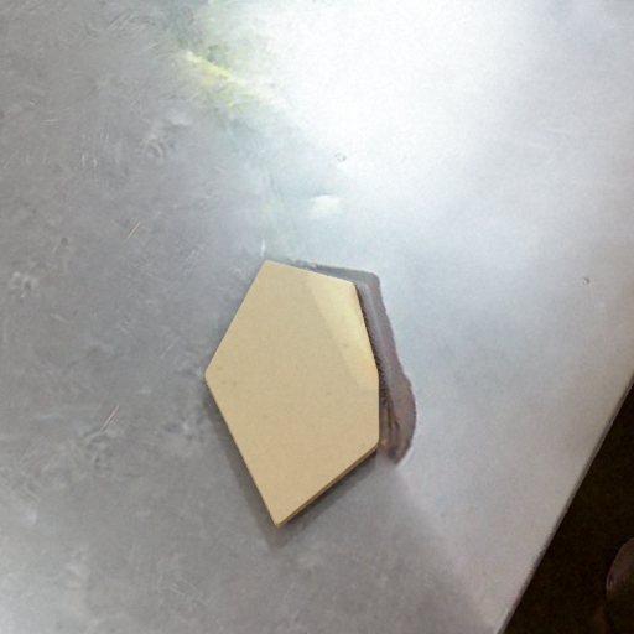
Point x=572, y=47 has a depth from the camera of 69.1 centimeters.
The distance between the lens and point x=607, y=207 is 60.6 centimeters.
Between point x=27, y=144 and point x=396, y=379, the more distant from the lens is point x=27, y=144.
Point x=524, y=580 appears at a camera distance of 46.8 centimeters.
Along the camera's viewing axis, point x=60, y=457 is 50.0 centimeters out.
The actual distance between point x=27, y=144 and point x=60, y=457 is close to 29.1 centimeters.
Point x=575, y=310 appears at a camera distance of 56.0 centimeters.
